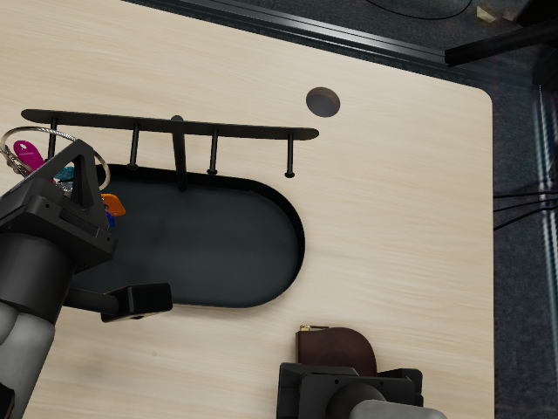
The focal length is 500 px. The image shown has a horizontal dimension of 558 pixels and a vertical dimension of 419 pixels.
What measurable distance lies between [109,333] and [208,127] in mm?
259

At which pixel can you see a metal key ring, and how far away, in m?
(30,157), 0.428 m

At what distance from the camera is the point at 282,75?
0.687 metres

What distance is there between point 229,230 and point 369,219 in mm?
178

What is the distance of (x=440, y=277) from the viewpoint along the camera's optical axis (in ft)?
2.036

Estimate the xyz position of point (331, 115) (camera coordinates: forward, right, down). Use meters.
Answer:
(0.699, 0.074, -0.132)

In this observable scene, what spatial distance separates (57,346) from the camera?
520 mm

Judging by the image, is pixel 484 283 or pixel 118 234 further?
pixel 484 283

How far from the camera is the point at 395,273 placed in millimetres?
612

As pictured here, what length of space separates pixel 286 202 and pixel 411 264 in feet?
0.579

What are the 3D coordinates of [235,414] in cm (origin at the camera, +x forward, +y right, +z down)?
(52.6, -4.6, 21.6)

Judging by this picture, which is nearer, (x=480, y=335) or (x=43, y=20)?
(x=480, y=335)

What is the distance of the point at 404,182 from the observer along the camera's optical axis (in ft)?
2.164

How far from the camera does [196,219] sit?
0.590 m

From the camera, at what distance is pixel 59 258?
12.91 inches

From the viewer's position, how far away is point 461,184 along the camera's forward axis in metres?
0.674

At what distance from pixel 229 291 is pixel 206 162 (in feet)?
0.543

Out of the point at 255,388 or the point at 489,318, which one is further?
the point at 489,318
